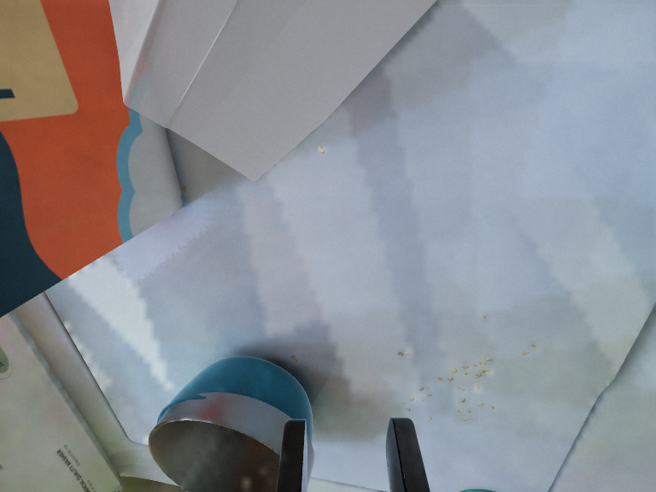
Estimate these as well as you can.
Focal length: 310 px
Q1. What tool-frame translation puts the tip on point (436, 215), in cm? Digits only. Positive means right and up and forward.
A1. (5.2, 4.0, 9.7)

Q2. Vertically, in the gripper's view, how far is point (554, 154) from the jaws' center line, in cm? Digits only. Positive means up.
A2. 7.5

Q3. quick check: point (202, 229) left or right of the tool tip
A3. left

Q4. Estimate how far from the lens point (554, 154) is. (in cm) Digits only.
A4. 14.9

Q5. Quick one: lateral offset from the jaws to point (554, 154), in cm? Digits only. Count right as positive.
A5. 10.0

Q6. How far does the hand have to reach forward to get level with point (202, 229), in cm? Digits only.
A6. 12.5

